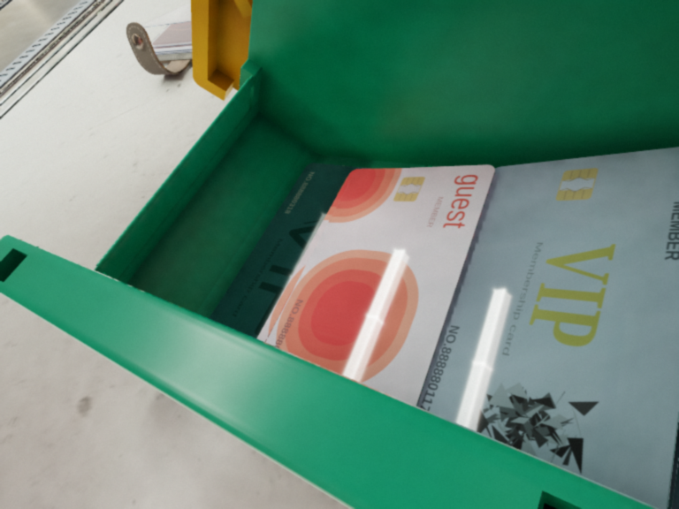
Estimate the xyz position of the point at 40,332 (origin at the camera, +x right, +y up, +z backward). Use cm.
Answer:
(-13.6, -3.5, -19.5)

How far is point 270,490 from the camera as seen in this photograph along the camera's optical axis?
0.119m

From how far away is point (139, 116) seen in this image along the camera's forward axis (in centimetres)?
28.9

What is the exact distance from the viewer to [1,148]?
348mm

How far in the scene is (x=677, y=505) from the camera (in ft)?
0.247

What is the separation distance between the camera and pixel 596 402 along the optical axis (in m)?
0.083

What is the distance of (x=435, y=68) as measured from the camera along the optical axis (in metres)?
0.128

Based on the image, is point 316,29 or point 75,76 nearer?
point 316,29

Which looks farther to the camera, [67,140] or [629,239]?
[67,140]

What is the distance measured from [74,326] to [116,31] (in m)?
0.458

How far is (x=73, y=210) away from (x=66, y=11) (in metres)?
0.478

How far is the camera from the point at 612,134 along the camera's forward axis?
0.119 meters

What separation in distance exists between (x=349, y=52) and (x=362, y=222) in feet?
0.179

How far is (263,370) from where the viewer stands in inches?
1.87

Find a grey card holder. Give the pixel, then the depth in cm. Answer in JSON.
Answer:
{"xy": [174, 32], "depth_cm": 33.1}

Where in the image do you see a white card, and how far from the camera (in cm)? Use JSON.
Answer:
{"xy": [299, 269], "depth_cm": 15.0}

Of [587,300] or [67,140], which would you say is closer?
[587,300]

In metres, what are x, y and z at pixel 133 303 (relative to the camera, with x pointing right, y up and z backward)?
(-0.030, -0.007, -0.062)

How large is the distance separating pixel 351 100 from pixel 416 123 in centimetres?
2.5
